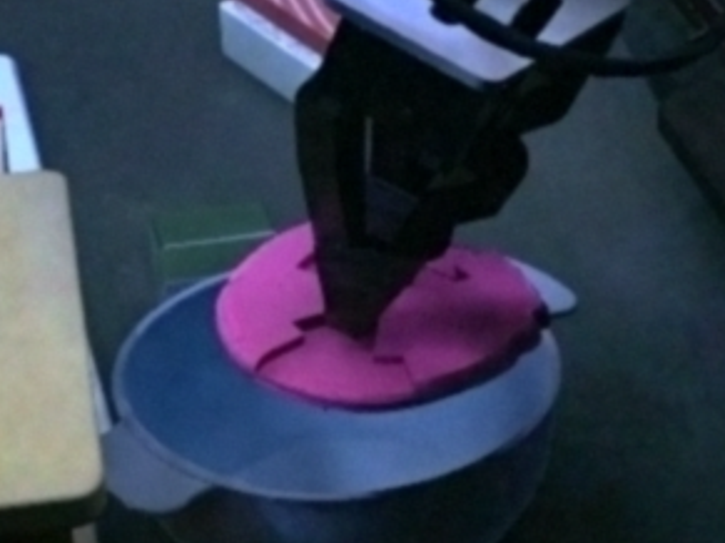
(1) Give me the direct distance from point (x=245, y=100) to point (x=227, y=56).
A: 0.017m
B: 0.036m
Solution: B
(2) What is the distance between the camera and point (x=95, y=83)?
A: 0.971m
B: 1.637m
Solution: A
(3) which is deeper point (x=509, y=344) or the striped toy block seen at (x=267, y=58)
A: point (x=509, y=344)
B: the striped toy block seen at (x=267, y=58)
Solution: B
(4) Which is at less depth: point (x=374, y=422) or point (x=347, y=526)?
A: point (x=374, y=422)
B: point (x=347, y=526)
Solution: B
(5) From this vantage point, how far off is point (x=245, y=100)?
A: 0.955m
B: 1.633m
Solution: A
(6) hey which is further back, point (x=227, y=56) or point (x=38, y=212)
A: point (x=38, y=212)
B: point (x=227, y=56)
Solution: B
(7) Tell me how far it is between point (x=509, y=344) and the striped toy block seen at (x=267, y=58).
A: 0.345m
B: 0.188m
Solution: A
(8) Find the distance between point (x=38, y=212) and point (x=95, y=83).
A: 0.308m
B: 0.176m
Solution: A
